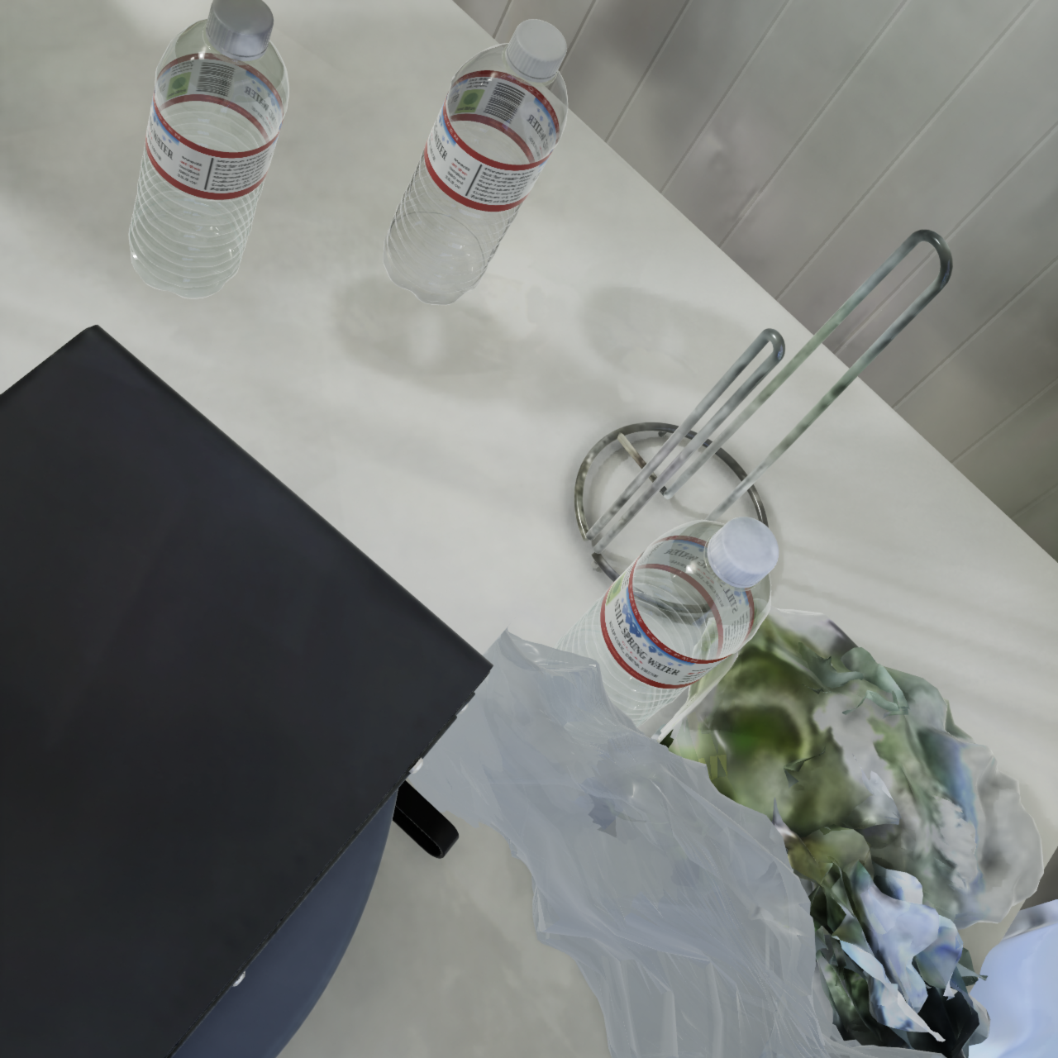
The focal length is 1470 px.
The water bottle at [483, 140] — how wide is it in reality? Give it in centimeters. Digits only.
6.1
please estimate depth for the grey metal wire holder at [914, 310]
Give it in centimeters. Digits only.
65.4
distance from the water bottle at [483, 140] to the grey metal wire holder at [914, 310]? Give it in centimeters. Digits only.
24.0
